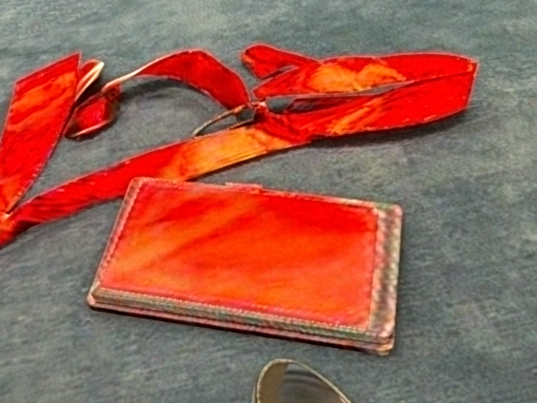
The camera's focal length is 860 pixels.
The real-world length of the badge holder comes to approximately 128 millimetres.
